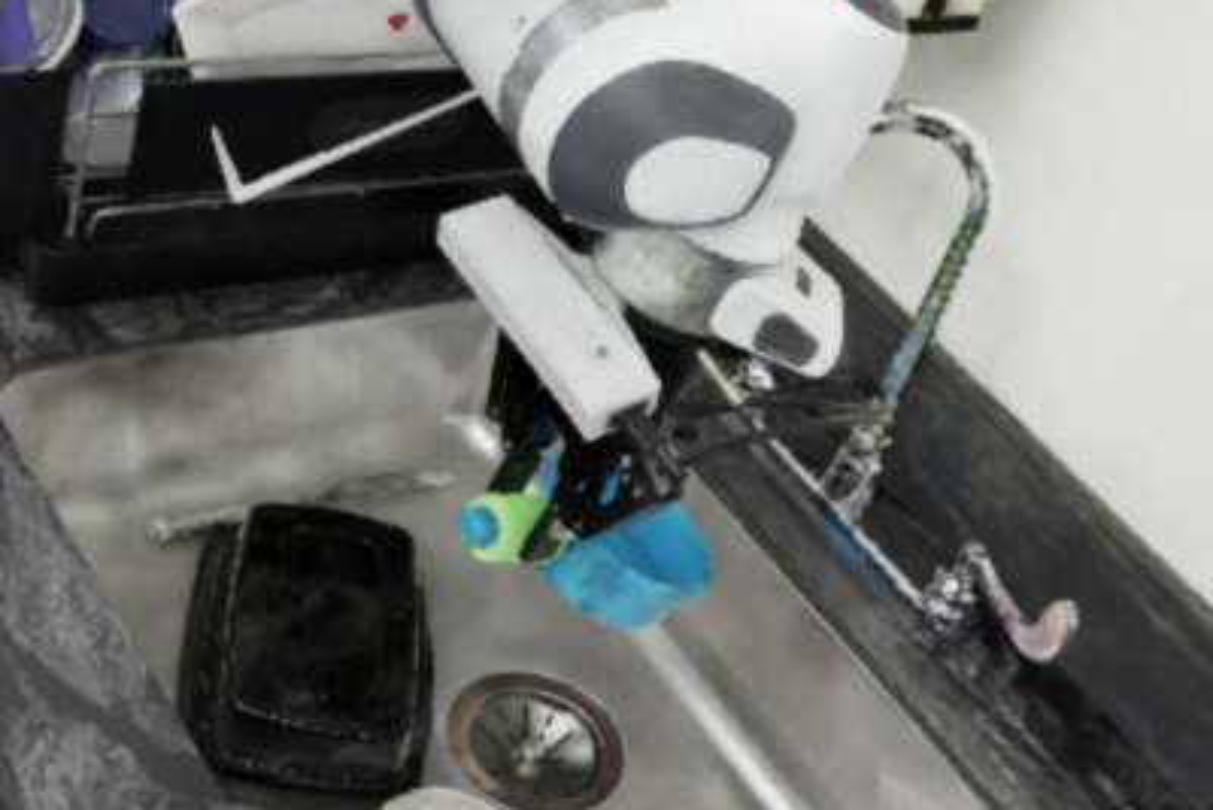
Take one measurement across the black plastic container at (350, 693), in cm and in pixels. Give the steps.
Real size ≈ 15.6 cm
Opposite edges: (181, 644), (433, 675)
Size in pixels = √((433 − 181)² + (675 − 644)²) = 254 px
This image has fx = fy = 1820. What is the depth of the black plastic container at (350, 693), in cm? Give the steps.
Distance = focal length × real size ÷ size in pixels = 1820 × 15.6 ÷ 254 = 111.8 cm
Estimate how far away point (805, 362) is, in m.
0.86
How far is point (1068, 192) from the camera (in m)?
1.08
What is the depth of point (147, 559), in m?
1.15
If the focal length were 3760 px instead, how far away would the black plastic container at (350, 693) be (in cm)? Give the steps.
Distance = focal length × real size ÷ size in pixels = 3760 × 15.6 ÷ 254 = 230.9 cm
